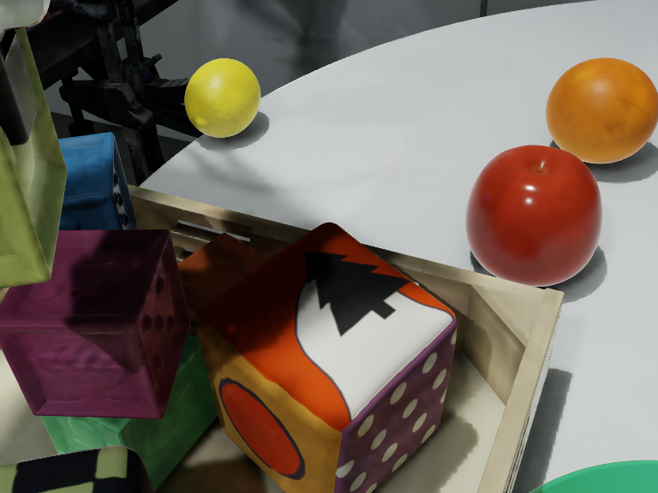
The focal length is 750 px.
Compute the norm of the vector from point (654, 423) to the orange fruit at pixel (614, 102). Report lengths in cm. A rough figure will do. 21 cm.
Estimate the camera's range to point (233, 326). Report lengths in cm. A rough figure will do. 29 cm.
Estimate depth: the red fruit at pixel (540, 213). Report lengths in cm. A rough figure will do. 39 cm.
